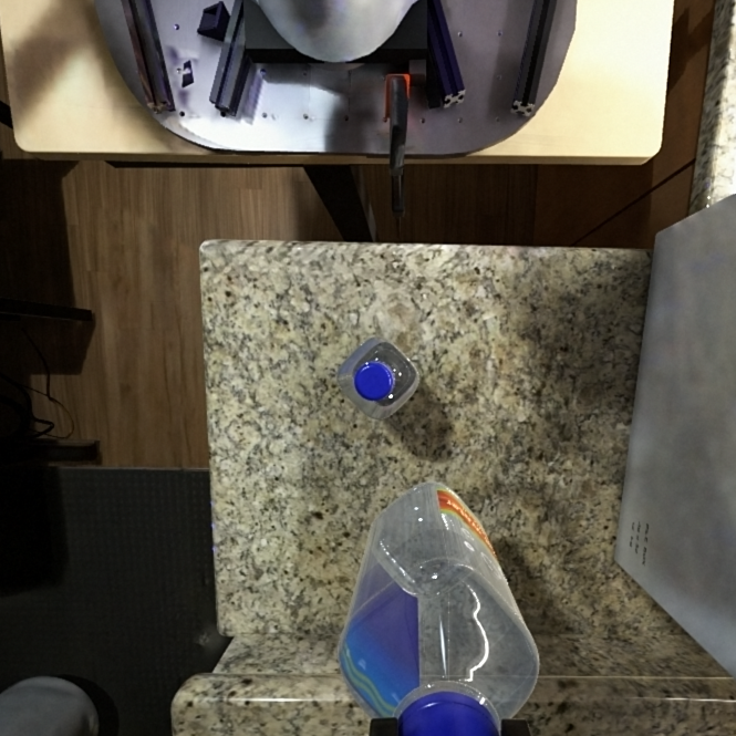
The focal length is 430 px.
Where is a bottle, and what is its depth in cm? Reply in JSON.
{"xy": [465, 604], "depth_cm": 14.5}
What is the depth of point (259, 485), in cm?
52.9
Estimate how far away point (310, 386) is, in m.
0.51
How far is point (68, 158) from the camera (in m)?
0.47
